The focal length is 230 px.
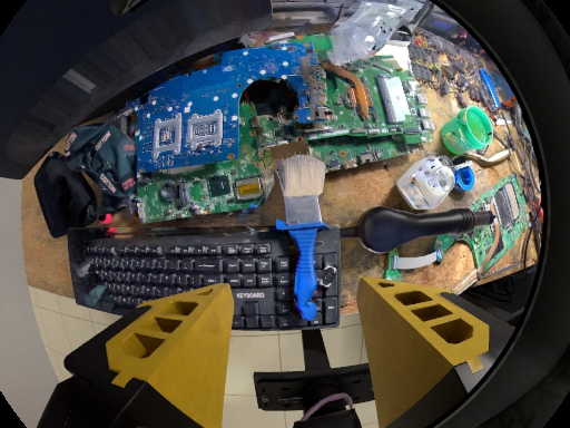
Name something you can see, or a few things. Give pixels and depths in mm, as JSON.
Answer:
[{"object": "blue bar", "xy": [482, 74], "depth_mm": 286}, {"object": "blue circuit board", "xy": [193, 119], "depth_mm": 261}, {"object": "green laptop motherboard", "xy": [497, 243], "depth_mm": 282}, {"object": "blue handled paint brush", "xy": [300, 217], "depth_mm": 265}]

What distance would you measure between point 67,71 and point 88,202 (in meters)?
0.216

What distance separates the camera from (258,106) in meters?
0.278

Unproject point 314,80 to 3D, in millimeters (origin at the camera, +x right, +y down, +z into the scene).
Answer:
(36, -163, 249)

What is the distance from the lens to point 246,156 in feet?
0.941

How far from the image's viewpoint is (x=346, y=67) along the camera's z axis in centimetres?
26.4

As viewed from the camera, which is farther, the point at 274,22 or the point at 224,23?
the point at 274,22

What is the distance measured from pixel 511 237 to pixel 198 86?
1.919ft

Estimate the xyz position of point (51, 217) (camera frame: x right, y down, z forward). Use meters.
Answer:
(-0.431, 0.007, 0.271)

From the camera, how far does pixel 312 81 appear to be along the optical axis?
24.9 cm

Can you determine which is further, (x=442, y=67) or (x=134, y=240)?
(x=442, y=67)

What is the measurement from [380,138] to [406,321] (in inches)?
11.00

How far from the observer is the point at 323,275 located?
26.8 centimetres

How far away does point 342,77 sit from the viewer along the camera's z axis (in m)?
0.265

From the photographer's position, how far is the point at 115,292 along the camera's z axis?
0.265 m

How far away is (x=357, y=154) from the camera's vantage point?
27.8 centimetres

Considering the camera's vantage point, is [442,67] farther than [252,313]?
Yes

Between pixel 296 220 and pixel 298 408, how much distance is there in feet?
1.013
